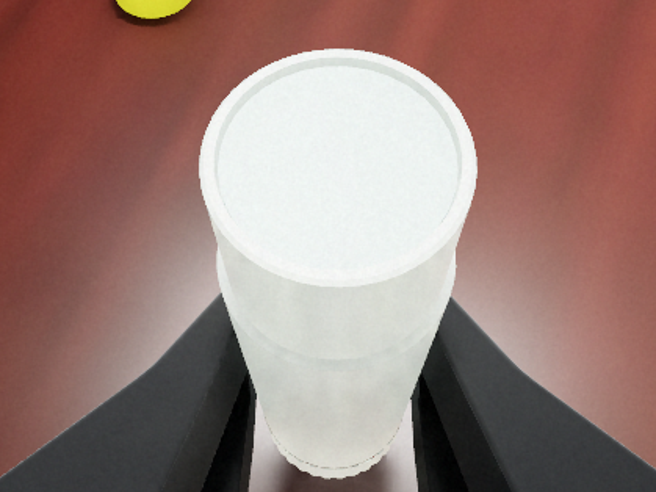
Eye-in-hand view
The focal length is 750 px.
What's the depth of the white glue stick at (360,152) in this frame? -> 62 mm
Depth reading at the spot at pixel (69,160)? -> 199 mm
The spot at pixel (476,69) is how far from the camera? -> 212 mm
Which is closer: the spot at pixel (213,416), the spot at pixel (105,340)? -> The spot at pixel (213,416)
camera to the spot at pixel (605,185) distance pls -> 196 mm
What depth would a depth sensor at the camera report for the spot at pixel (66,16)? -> 220 mm
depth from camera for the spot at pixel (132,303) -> 183 mm
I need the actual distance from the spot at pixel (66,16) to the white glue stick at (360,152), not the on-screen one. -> 188 mm
